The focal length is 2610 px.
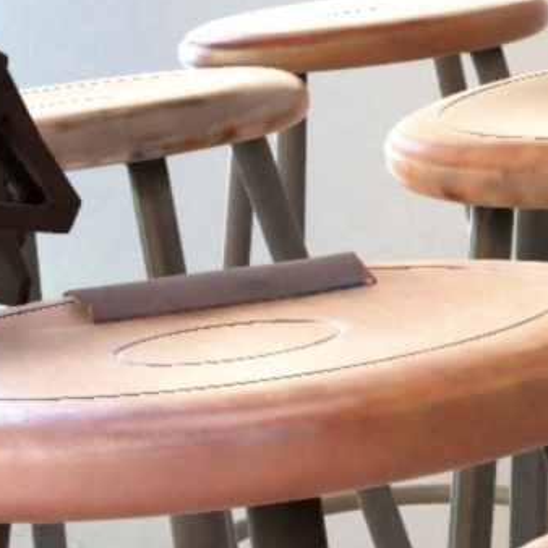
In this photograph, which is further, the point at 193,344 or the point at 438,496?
the point at 438,496

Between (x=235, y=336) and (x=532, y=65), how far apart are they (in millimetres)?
1958

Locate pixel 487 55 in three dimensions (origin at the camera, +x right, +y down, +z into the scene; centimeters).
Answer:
(17.0, -17.4, 207.7)

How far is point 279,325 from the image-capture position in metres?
0.998

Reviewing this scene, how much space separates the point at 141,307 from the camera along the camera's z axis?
1.038m

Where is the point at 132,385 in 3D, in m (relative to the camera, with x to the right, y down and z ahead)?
(-0.048, 0.037, 0.877)

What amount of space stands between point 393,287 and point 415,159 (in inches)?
14.59

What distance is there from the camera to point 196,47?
83.24 inches

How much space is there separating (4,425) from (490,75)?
1.291 meters

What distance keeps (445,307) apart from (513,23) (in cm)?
112.7

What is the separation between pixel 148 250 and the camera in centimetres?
161.4

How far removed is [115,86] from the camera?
71.18 inches

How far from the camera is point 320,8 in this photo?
7.373 feet

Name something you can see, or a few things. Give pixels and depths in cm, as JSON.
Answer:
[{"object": "orange wooden stool", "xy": [247, 391], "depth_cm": 82.6}, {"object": "dark rectangular sheet", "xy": [106, 297], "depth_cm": 105.1}]

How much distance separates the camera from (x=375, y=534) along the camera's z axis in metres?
1.854

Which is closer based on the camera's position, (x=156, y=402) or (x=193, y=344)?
(x=156, y=402)

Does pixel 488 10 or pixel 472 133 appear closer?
pixel 472 133

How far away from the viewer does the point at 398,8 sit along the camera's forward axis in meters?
2.187
